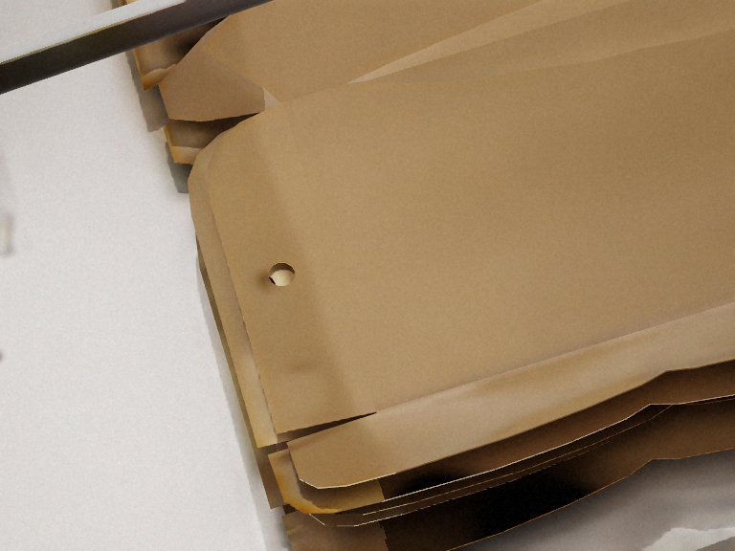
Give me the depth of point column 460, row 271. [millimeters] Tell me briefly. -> Roughly 831 mm.
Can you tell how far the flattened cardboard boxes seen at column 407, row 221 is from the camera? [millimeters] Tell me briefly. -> 841 mm from the camera.
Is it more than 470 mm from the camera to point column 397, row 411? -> yes
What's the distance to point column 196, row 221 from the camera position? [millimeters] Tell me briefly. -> It's 847 mm away.
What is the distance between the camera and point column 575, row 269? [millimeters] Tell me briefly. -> 827 mm or so.
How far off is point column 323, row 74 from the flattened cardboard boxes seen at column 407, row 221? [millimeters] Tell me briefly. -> They're about 65 mm apart.
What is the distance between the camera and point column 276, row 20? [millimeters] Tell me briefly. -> Maybe 874 mm.
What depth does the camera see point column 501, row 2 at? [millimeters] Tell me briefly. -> I'd say 872 mm.
